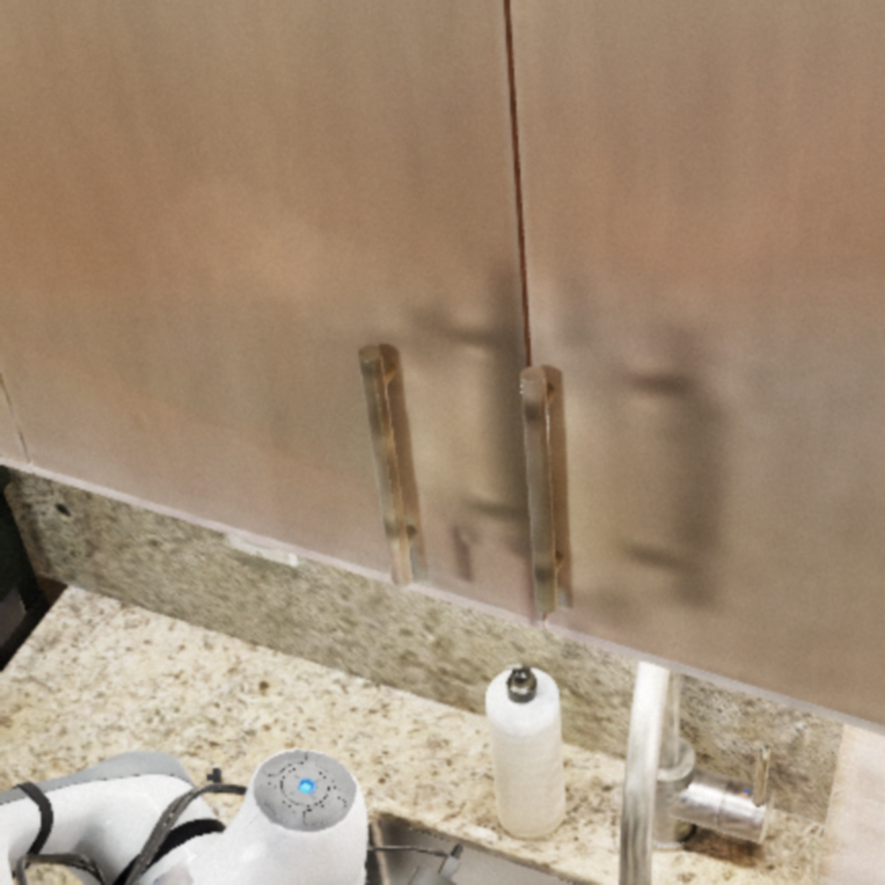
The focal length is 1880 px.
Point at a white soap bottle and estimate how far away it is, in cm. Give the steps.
Position in the image: (537, 814)
Endpoints: (491, 757), (561, 751)
Apparent size = √((561 − 491)² + (757 − 751)²) = 70 px
Real size ≈ 5.9 cm
Distance = focal length × real size / apparent size = 1880 × 5.9 / 70 = 158.5 cm
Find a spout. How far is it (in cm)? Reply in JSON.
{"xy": [662, 689], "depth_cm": 134.3}
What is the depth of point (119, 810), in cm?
127.4
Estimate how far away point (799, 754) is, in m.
1.610
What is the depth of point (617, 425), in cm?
94.2
